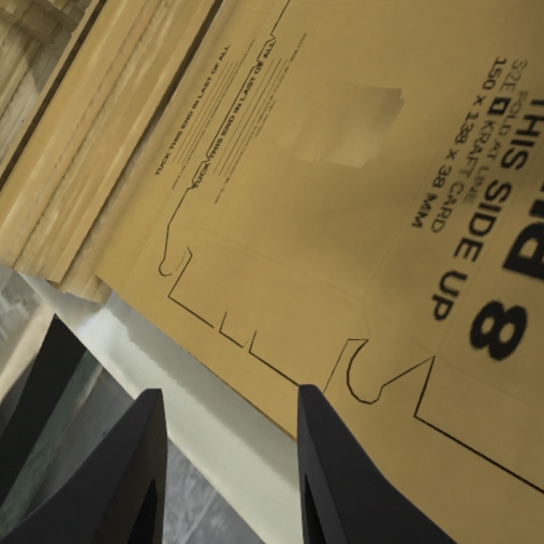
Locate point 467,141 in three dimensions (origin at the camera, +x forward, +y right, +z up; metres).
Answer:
(0.250, 0.077, 0.052)

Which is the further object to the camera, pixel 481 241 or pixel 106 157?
pixel 106 157

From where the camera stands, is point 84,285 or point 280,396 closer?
point 280,396

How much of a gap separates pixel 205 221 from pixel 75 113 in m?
0.127

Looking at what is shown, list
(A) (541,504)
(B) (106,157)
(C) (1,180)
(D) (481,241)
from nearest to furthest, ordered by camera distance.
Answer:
(A) (541,504) → (D) (481,241) → (C) (1,180) → (B) (106,157)

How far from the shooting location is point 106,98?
0.424m

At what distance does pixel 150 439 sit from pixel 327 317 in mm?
174

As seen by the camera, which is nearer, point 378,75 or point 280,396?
point 280,396

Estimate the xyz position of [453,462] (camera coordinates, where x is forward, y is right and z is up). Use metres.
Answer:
(0.203, 0.057, -0.061)

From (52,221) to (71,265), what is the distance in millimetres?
37

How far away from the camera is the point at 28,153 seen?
1.330 feet

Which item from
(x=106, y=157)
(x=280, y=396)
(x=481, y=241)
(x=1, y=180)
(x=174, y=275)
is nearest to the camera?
(x=481, y=241)

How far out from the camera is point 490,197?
0.232m

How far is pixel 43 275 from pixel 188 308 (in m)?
0.145

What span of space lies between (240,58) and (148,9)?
7.1 centimetres

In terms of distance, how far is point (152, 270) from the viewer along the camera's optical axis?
0.381m

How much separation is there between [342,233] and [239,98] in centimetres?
15.1

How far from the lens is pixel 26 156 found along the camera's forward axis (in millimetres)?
405

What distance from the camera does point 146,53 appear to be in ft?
1.408

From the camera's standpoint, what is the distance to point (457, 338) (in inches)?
8.65

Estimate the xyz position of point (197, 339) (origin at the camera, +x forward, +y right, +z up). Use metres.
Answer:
(0.323, -0.037, -0.034)

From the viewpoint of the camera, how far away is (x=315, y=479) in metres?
0.088

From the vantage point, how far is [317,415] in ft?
0.320
